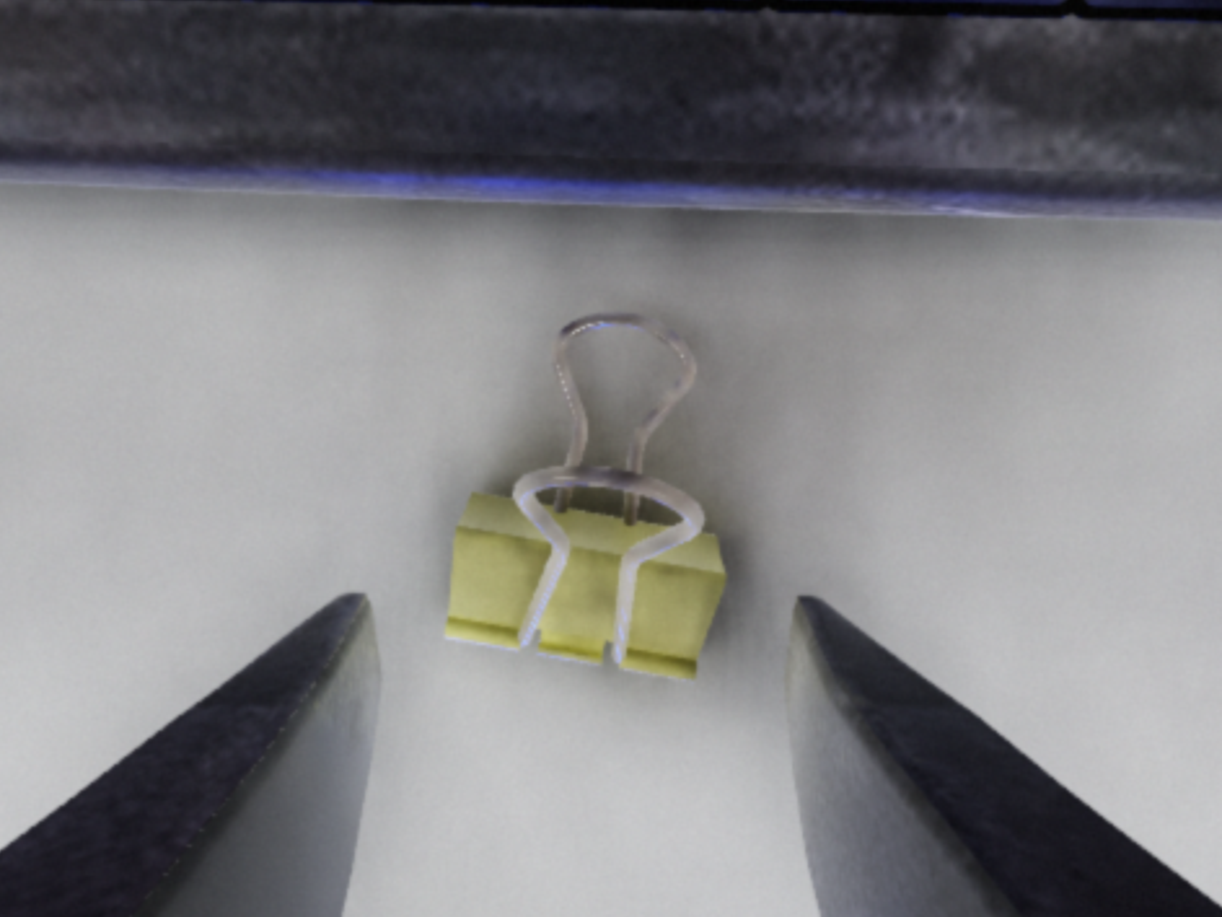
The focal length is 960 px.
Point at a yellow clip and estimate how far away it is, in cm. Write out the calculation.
Location: (591, 573)
Endpoints: (572, 660), (633, 313)
Span in the image = sqrt((633 - 572)**2 + (660 - 313)**2) = 352 px
Real span ~ 3.6 cm
Depth = focal length * real span / span in the image = 960 * 3.6 / 352 = 9.8 cm
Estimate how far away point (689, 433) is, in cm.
10.0
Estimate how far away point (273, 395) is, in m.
0.100
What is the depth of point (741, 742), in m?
0.105
